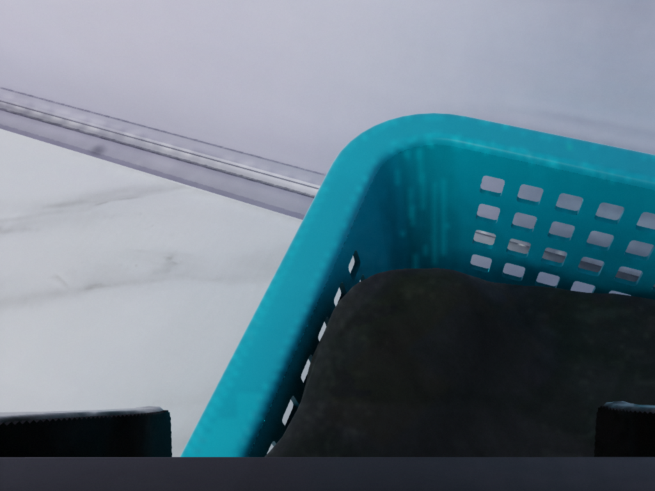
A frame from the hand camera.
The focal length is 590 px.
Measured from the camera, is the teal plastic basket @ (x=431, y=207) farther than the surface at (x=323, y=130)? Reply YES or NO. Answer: NO
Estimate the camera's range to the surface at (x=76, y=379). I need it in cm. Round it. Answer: I'd estimate 26 cm.
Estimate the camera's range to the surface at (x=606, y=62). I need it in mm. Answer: That's 234 mm.
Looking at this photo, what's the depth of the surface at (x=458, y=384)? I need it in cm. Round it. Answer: I'd estimate 15 cm.
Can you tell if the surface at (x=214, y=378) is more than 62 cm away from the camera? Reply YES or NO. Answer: NO
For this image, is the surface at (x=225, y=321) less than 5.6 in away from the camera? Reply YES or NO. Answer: NO
